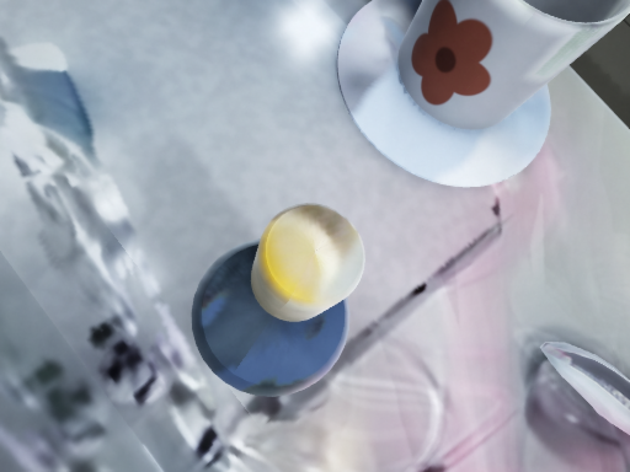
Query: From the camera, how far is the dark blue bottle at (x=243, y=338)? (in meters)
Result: It's 0.135 meters away.
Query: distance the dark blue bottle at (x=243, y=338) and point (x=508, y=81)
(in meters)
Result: Best guess: 0.195 meters.
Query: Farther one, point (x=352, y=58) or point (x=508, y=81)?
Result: Point (x=352, y=58) is further away.
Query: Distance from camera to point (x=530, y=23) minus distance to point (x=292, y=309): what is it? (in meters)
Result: Point (x=530, y=23) is 0.086 meters farther back.
